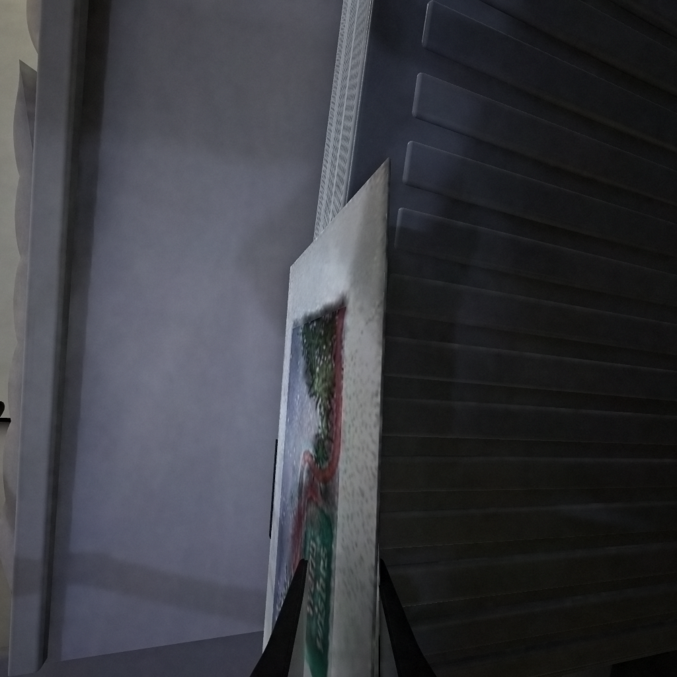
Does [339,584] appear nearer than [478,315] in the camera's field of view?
Yes

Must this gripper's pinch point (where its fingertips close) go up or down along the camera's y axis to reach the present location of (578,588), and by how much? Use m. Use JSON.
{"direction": "down", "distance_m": 0.098}

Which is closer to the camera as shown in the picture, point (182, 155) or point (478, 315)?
point (478, 315)

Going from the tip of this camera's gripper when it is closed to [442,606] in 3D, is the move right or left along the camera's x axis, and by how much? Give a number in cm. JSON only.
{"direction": "right", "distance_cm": 6.5}

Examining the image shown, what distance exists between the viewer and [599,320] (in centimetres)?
18.2

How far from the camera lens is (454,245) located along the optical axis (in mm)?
153

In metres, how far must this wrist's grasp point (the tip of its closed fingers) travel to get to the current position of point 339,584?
0.012

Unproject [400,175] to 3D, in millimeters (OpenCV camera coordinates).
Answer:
(32, -83, 143)

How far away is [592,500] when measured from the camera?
19.7cm

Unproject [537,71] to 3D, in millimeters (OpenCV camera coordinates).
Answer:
(109, -146, 154)

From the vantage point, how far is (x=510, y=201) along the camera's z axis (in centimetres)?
15.7

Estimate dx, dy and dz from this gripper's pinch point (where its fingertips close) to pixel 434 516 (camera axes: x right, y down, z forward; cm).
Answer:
(5.6, 2.3, 6.8)

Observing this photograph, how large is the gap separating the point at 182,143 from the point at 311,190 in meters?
0.107

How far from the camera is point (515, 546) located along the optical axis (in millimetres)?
185

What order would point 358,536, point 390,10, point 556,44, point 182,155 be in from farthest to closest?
point 182,155 > point 556,44 > point 390,10 > point 358,536

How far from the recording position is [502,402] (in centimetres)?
17.3

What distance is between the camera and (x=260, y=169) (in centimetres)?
23.9

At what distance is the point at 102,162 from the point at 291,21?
0.193m

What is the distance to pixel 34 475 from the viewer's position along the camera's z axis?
8.36 inches

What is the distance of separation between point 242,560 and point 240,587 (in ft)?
0.092

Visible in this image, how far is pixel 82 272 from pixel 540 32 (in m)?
0.336

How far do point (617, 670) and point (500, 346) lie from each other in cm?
66.1

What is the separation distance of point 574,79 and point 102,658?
57.0 cm

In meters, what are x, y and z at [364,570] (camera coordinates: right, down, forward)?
(0.009, 0.076, 0.091)

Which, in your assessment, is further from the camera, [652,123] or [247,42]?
[247,42]

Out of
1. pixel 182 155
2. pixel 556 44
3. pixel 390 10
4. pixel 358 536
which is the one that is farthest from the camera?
pixel 182 155

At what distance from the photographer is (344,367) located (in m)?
0.117
